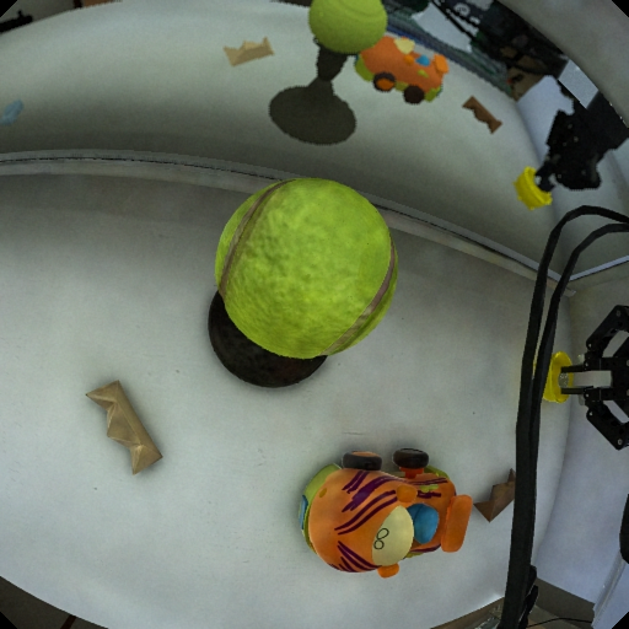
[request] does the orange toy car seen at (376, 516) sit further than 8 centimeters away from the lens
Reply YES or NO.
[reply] YES
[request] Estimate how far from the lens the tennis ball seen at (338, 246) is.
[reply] Roughly 7 centimeters
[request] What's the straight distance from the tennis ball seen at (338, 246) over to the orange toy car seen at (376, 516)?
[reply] Roughly 16 centimeters
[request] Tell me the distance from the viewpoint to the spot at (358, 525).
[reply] Roughly 15 centimeters
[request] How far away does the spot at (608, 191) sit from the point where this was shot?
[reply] Roughly 14 centimeters
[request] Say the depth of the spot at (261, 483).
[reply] Roughly 19 centimeters
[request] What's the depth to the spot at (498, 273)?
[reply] Roughly 29 centimeters
